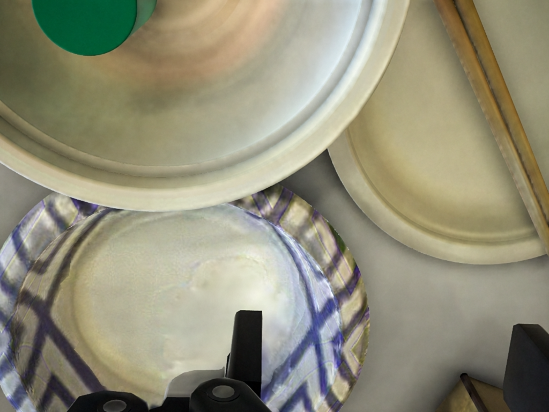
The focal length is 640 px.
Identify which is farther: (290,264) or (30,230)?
(290,264)

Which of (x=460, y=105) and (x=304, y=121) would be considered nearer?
(x=304, y=121)

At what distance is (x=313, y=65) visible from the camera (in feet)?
0.718

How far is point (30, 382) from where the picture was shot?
25.7 centimetres

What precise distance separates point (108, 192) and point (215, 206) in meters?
0.070

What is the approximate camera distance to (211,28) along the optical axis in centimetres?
24.4

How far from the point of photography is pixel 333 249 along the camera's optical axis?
24.2 cm

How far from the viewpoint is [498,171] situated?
10.83 inches

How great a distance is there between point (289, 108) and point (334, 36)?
2.8cm

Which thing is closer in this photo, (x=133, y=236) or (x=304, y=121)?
(x=304, y=121)

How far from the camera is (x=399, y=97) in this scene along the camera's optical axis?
0.260m

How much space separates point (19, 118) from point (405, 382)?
21.5cm

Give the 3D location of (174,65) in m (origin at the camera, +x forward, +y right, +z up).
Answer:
(0.248, -0.039, 0.054)

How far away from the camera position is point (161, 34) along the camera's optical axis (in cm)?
24.3

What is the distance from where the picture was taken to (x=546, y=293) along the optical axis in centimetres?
30.2

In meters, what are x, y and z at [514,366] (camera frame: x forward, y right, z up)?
(0.159, 0.060, -0.040)

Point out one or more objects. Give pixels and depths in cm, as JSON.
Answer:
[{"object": "wooden chopsticks", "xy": [458, 37], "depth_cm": 23.3}]

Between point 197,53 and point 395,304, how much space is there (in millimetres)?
145
